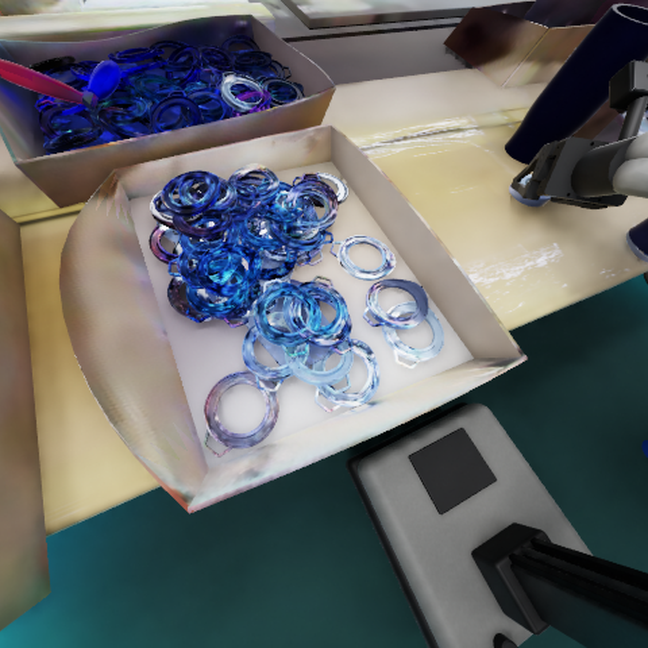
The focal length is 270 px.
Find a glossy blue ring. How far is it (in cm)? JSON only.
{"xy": [250, 257], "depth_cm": 30.8}
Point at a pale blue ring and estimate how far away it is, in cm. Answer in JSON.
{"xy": [389, 332], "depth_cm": 29.9}
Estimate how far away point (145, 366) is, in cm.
25.5
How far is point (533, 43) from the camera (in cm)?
52.3
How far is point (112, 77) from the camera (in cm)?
33.7
